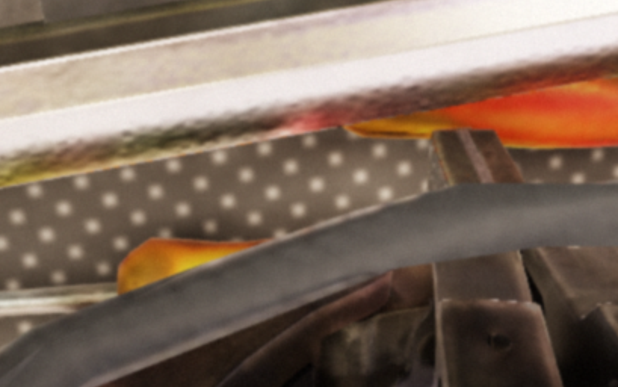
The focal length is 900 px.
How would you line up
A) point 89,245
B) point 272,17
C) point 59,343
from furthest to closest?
point 89,245 > point 272,17 > point 59,343

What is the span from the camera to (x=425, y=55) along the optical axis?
5.27 inches

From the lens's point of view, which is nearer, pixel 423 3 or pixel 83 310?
pixel 83 310

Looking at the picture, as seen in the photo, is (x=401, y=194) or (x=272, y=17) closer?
(x=272, y=17)

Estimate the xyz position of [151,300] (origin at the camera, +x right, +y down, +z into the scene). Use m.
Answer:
(-0.009, 0.006, 0.052)

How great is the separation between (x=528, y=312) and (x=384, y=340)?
0.02 metres

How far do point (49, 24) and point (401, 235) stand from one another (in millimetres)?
141

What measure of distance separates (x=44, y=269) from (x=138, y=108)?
0.08 m

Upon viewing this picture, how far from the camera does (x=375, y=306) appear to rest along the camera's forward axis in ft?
0.37

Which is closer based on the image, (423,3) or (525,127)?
(423,3)

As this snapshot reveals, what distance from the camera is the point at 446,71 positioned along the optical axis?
0.443 ft

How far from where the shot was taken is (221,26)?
134 millimetres

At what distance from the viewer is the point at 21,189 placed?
19.0 cm

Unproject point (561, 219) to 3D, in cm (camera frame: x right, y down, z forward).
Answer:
(1.8, 0.2, 6.4)

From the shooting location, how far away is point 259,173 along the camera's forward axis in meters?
0.19

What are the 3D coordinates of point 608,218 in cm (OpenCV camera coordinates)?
(2.2, 0.2, 6.6)

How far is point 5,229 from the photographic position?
0.19 metres

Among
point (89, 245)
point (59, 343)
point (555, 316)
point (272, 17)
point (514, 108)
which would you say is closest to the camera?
point (59, 343)

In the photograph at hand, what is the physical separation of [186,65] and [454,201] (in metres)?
0.08

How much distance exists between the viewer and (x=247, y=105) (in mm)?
133

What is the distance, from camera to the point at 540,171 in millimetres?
201

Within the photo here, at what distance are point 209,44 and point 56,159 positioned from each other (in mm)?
28

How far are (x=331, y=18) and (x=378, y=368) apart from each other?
0.05m
